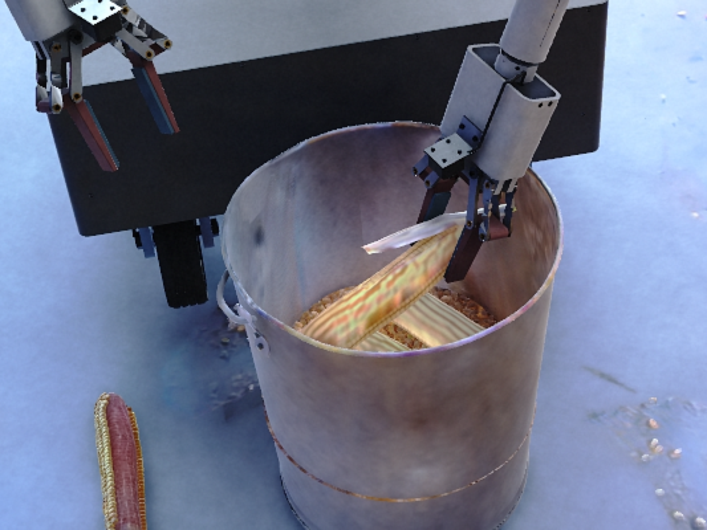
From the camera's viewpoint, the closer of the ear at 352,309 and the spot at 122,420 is the ear at 352,309.
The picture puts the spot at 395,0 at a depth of 1.51 metres.
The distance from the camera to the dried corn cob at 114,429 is 1.62 metres.
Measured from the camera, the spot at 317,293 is 1.58 metres away.
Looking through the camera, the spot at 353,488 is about 1.43 metres away.
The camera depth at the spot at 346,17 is 1.50 metres.
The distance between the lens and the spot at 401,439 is 1.35 metres.
